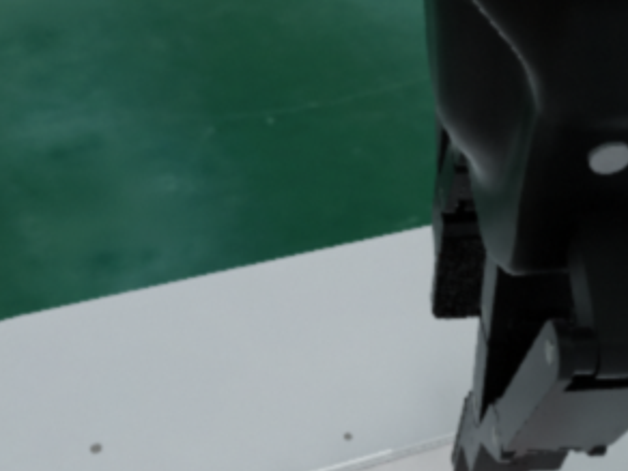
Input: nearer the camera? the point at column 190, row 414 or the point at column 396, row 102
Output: the point at column 190, row 414
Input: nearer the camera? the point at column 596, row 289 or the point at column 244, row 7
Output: the point at column 596, row 289
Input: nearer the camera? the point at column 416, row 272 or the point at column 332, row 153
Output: the point at column 416, row 272
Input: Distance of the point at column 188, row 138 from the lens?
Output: approx. 5.8 feet
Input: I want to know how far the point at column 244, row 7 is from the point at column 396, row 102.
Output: approx. 1.7 feet
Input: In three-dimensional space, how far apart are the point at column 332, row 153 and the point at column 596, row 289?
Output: approx. 5.2 feet
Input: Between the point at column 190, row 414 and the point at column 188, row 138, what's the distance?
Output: approx. 4.7 feet
